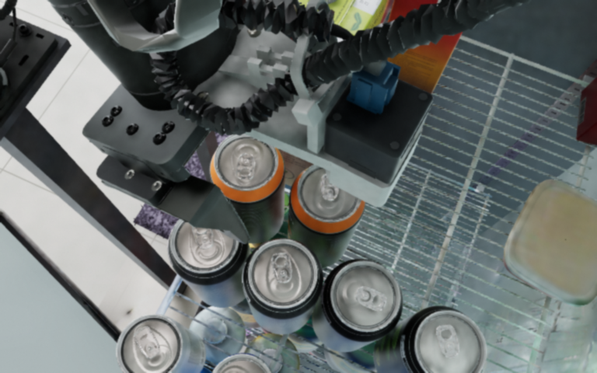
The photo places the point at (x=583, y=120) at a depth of 24.4 inches.
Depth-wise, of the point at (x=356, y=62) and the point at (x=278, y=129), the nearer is the point at (x=356, y=62).
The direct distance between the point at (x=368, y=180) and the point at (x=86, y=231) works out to 67.1 inches.
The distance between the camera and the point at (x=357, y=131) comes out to 6.8 inches.
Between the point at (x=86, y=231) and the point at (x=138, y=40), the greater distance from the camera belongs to the point at (x=86, y=231).
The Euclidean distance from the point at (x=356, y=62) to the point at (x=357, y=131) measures 1.3 inches.
